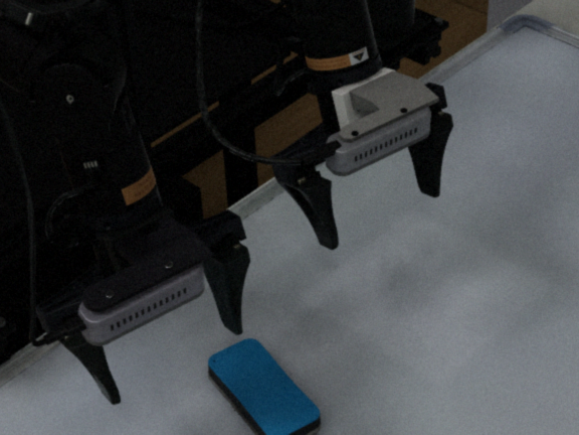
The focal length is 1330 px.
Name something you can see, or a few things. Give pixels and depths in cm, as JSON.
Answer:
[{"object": "blue rounded slab", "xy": [271, 405], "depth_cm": 107.1}]

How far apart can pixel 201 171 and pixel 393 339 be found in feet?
4.762

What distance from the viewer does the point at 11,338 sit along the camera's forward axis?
1.531 meters

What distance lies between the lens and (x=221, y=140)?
3.229ft

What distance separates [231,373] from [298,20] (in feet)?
0.962

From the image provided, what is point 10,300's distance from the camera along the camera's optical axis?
5.031ft

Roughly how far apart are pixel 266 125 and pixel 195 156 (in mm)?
1281

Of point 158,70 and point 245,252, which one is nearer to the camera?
point 245,252

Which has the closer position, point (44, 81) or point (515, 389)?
point (44, 81)

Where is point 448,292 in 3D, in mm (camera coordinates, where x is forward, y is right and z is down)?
(1187, 142, 67)

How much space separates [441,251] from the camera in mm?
1229

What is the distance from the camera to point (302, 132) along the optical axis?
264.4cm

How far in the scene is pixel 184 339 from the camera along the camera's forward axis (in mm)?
1154

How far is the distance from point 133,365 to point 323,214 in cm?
21.3

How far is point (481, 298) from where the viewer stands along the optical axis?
3.871 feet

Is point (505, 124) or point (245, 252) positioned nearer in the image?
point (245, 252)

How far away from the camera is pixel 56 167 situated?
1345 mm

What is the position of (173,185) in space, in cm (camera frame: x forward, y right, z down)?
(168.4, -14.7, -4.0)
